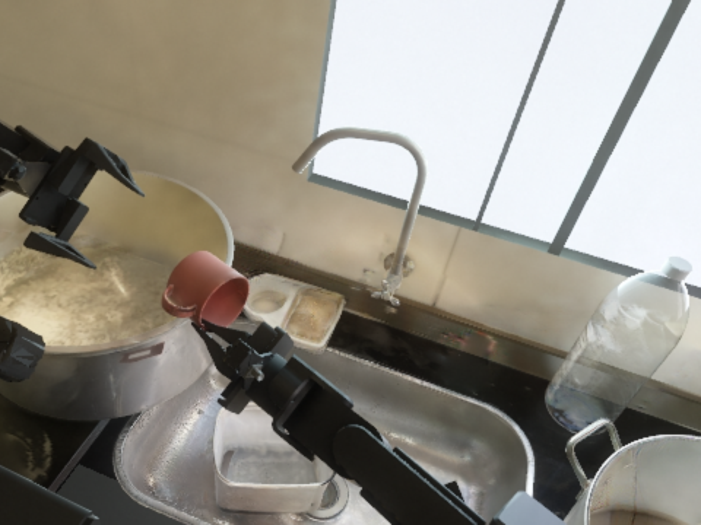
In camera coordinates, the white soap holder at pixel (260,306) has a depth of 41.0 inches.
The distance from the camera to the clear plastic bottle at pixel (603,349) comes out to 32.9 inches.
The distance separating the pink mug at pixel (196,295) and the white soap holder at pixel (260,306) is roughly 16.1 inches.
The tan soap bar at pixel (313,309) sits 40.6 inches from the camera.
By my estimate, the pink mug at pixel (196,295) is 25.0 inches from the camera.
